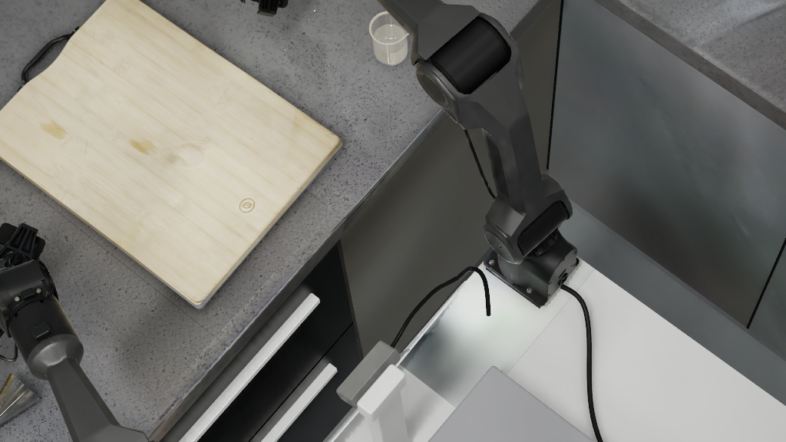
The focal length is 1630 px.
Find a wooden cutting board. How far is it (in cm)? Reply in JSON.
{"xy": [182, 118], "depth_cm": 204.2}
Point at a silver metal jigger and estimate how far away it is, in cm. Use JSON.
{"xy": [13, 405], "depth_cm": 188.3}
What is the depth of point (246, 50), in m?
2.10
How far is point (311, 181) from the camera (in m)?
2.01
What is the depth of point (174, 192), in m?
2.00
